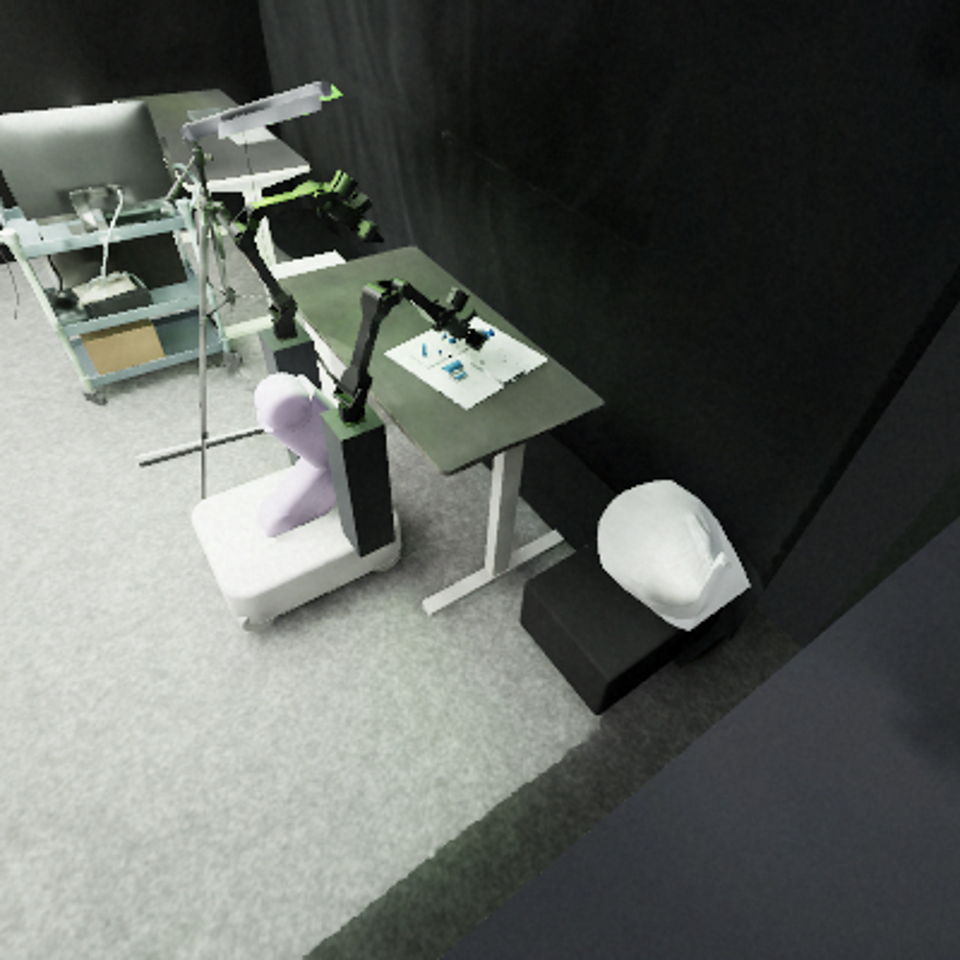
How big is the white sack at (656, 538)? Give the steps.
True size: about 47.3 cm
Opposite edges: (616, 499), (722, 604)
Size in the image = sqrt((722 - 616)^2 + (604 - 499)^2) = 149 px
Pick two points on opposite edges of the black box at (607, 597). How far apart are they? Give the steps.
True size: about 49.0 cm
Opposite edges: (573, 554), (663, 667)
Size in the image = sqrt((663 - 573)^2 + (667 - 554)^2) = 144 px
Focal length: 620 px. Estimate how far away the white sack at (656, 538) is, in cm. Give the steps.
Distance = focal length * true size / size in the image = 620 * 47.3 / 149 = 196.8 cm
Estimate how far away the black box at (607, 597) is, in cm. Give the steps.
Distance = focal length * true size / size in the image = 620 * 49.0 / 144 = 211.0 cm
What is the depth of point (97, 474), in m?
2.644
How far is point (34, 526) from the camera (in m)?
2.432
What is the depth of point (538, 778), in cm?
191.4
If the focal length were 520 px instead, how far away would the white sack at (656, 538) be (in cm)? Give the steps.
Distance = focal length * true size / size in the image = 520 * 47.3 / 149 = 165.1 cm
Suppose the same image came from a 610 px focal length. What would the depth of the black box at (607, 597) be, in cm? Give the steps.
Distance = focal length * true size / size in the image = 610 * 49.0 / 144 = 207.6 cm
